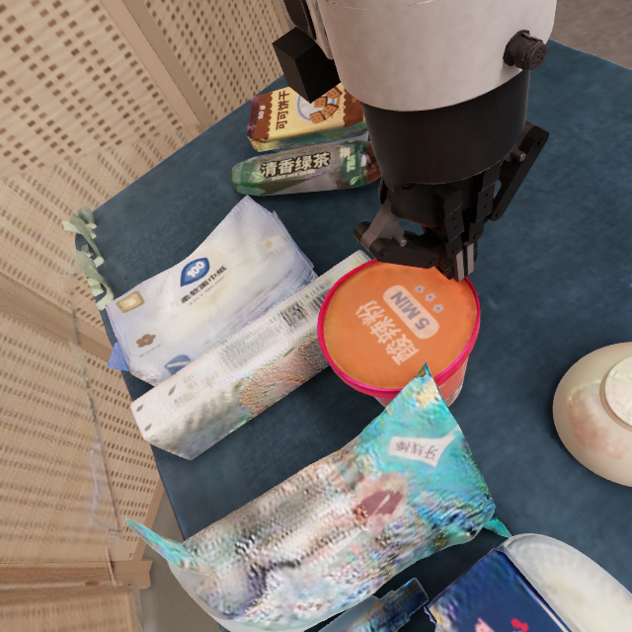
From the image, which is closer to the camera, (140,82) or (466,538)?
(466,538)

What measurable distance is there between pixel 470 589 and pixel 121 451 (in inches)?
42.74

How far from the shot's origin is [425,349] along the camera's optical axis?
1.053ft

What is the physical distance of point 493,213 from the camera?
28.7 cm

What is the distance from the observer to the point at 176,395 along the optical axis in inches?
16.56

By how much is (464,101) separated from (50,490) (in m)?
1.09

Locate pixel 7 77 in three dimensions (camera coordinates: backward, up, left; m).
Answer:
(-0.663, 0.351, 0.454)

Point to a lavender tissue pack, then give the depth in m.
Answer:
(263, 250), 0.444 m

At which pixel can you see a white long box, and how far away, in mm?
(270, 372), 424 mm

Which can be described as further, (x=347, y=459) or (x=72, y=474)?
(x=72, y=474)

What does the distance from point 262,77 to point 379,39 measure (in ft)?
3.37

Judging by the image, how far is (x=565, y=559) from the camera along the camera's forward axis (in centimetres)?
24.5

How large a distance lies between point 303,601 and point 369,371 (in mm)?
154

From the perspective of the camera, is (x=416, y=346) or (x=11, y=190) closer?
(x=416, y=346)

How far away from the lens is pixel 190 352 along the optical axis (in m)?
0.43

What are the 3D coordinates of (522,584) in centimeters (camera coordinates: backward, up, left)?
(-20.9, -12.5, -9.6)

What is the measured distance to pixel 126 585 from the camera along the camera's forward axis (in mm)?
1120

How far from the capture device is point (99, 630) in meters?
0.99

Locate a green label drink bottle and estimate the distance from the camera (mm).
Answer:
(320, 172), 551 mm

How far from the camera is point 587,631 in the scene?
0.22 m
